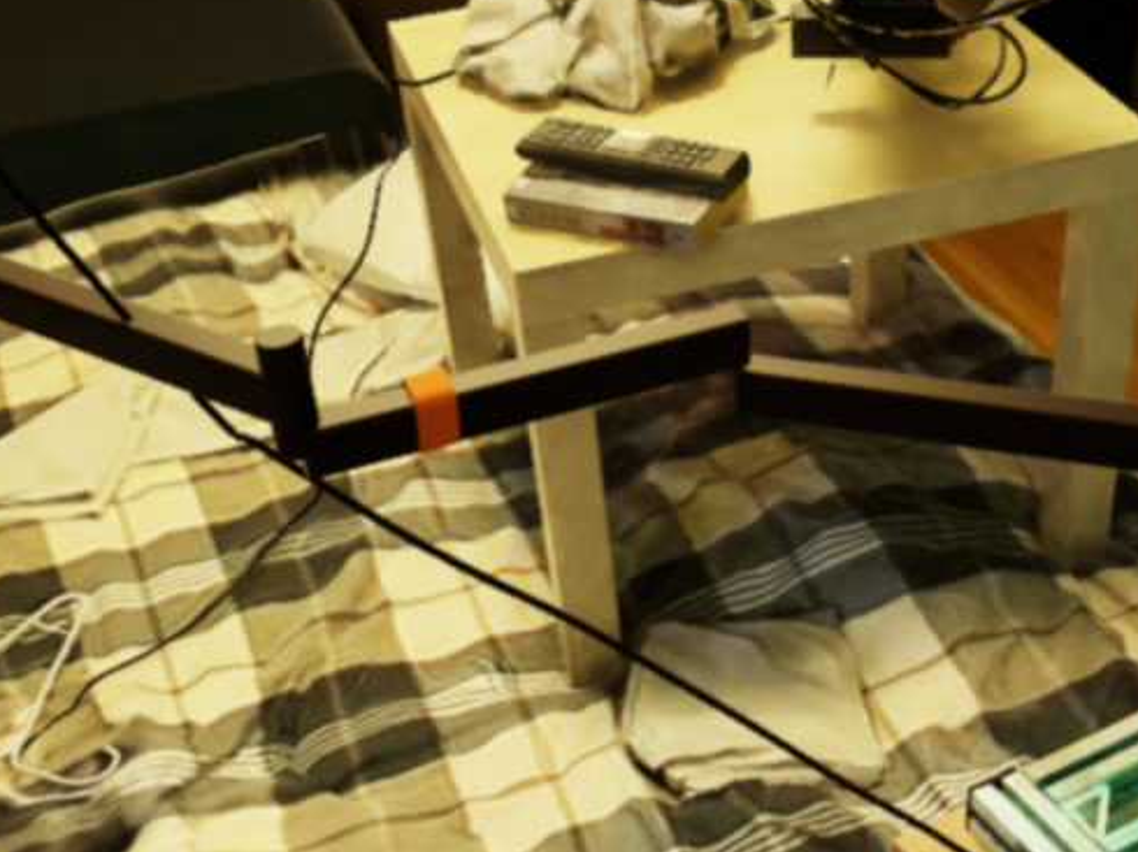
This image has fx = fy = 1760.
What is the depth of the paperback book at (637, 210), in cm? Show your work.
Real size ≈ 17.9 cm
Opposite edges: (504, 200), (729, 217)
Size in the image = √((729 − 504)² + (217 − 200)²) = 226 px
Depth = focal length × real size / size in the image = 1760 × 17.9 / 226 = 139.4 cm
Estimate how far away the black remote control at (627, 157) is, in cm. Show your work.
Real size ≈ 18.4 cm
Opposite edges: (523, 139), (747, 178)
Size in the image = √((747 − 523)² + (178 − 139)²) = 227 px
Depth = focal length × real size / size in the image = 1760 × 18.4 / 227 = 142.7 cm
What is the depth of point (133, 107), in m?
2.83
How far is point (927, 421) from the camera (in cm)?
69.9
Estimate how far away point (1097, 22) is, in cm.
338.3
